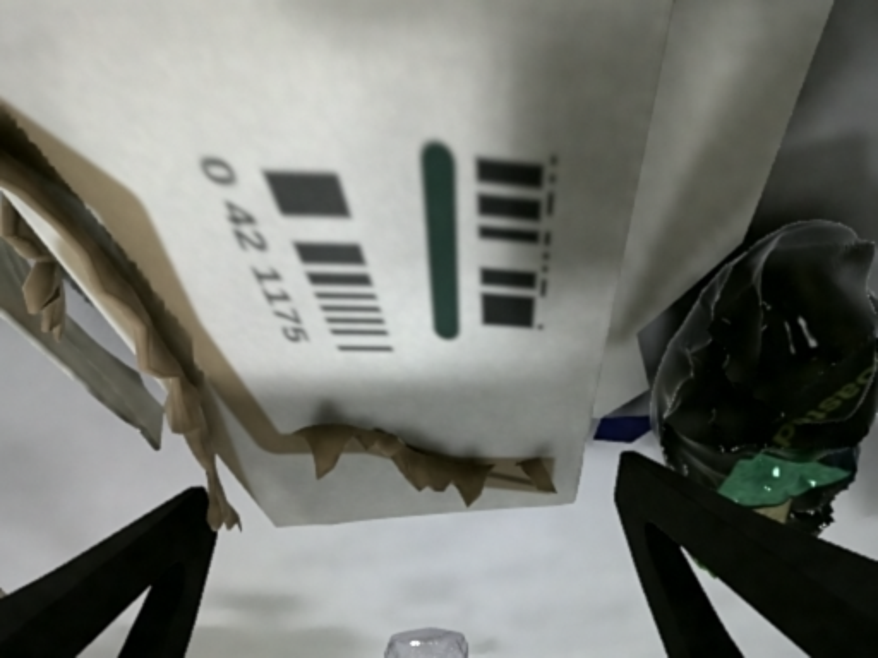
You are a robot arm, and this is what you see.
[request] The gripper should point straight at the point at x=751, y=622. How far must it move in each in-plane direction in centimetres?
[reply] right by 26.2, then down by 29.7
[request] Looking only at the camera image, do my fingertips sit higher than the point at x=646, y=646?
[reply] yes
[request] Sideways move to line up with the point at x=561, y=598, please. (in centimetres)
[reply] right by 8.6
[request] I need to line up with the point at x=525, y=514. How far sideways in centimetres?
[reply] right by 4.3
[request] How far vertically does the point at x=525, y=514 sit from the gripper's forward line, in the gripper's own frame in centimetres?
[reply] down by 7.3
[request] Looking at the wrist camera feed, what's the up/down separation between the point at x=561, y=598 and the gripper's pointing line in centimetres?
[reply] down by 19.8
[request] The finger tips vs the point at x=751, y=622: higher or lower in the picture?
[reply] higher
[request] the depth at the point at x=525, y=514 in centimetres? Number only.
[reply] 19.4
